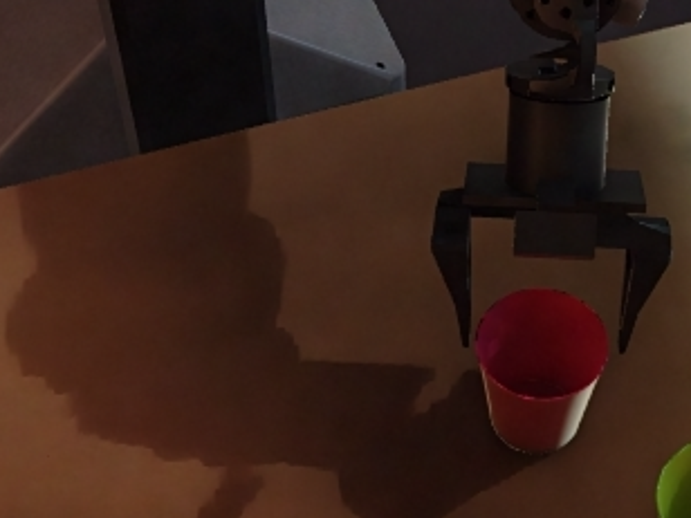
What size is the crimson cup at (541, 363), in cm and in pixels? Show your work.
Actual size ≈ 9.8 cm
Opposite edges: (541, 289), (541, 452)
Size in pixels = 452 − 289 = 163 px
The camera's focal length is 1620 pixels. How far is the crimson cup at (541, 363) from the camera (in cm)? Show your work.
Distance from the camera = focal length × actual size ÷ size in pixels = 1620 × 9.8 ÷ 163 = 97.4 cm
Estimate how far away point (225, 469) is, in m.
0.960
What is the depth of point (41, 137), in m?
1.567
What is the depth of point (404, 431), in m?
0.982
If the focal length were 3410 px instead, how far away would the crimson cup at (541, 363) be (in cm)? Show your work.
Distance from the camera = focal length × actual size ÷ size in pixels = 3410 × 9.8 ÷ 163 = 205.0 cm
